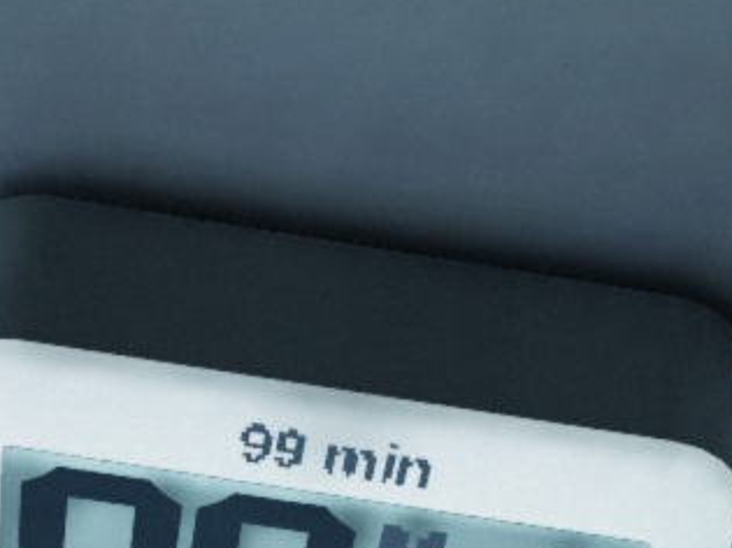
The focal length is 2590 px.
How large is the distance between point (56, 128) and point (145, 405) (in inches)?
1.19

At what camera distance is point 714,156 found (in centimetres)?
24.8

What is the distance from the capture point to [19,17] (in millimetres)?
244

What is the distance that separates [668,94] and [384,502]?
0.158ft

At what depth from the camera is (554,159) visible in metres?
0.251

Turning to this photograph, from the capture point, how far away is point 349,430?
243 mm

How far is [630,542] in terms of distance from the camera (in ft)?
0.827

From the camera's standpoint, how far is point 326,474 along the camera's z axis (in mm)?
249

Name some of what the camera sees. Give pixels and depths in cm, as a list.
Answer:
- timer [140, 458]: 25.0 cm

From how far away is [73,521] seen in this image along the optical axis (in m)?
0.258

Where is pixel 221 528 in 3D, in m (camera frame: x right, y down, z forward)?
(-0.014, 0.025, 0.256)

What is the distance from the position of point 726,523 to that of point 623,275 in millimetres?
29

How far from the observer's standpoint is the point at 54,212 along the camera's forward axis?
255 millimetres

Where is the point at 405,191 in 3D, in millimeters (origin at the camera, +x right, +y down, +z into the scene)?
(4, -8, 256)

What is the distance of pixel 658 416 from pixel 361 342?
0.029 m
